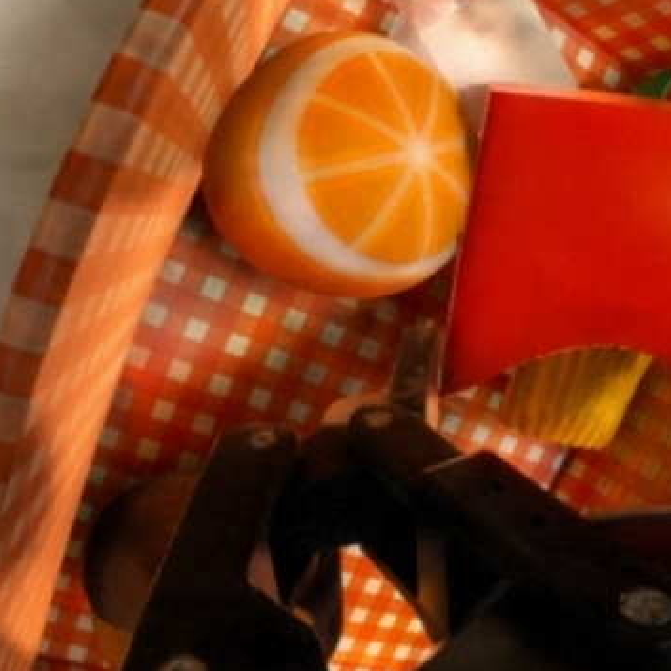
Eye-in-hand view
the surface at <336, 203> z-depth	12.6 centimetres
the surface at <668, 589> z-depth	6.8 centimetres
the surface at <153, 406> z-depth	16.8 centimetres
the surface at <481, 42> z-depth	14.9 centimetres
